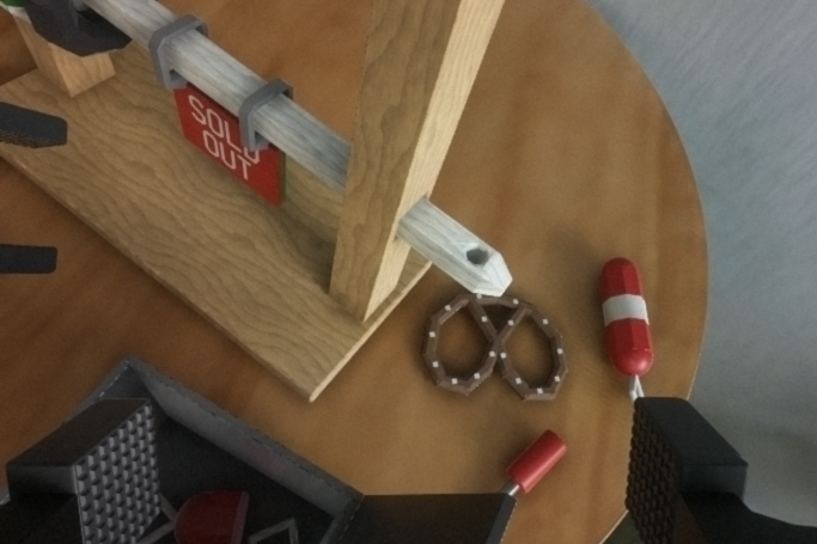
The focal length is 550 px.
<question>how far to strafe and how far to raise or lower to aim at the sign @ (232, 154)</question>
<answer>92mm to the left, 39mm up</answer>
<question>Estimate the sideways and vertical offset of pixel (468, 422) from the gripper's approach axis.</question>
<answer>14mm to the right, 90mm down</answer>
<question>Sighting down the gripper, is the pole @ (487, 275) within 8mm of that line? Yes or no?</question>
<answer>no</answer>
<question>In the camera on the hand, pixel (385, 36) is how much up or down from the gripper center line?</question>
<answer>71mm up</answer>
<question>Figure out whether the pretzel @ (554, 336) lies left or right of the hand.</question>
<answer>right</answer>
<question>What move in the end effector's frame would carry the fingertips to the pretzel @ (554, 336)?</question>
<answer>61mm to the right, 58mm down, 212mm forward</answer>
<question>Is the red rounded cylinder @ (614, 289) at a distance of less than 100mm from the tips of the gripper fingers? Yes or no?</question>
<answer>no</answer>
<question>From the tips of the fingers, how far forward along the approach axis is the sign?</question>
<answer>182mm</answer>
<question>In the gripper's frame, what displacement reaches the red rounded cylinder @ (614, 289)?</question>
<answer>97mm to the right, 37mm down, 229mm forward</answer>
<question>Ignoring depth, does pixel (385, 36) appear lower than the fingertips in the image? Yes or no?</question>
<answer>no</answer>
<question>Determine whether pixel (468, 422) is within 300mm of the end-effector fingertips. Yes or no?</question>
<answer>yes</answer>
